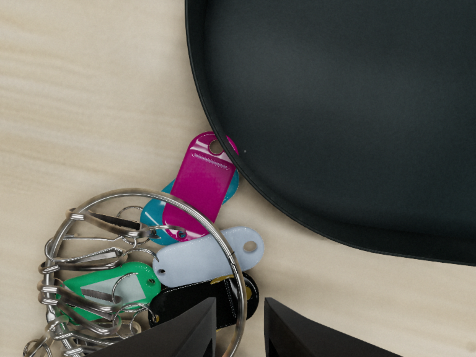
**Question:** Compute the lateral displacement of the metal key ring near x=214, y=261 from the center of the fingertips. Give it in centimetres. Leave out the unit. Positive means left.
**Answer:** 1.1

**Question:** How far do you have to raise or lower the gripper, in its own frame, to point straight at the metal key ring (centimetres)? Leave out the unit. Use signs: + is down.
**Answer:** -1.2

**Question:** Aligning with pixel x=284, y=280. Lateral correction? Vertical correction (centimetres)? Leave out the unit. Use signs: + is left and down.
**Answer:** (-2.0, -0.1)

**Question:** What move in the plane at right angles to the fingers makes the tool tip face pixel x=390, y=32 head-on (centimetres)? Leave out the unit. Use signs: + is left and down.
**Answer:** (-5.9, -10.5)

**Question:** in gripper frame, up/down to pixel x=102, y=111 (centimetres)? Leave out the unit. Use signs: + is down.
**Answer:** -7.5

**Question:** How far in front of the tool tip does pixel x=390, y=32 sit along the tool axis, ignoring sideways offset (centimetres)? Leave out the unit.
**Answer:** 1.9

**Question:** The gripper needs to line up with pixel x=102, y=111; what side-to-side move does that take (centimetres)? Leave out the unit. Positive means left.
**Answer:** 5.7

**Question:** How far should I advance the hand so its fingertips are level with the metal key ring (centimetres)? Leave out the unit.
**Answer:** 1.7

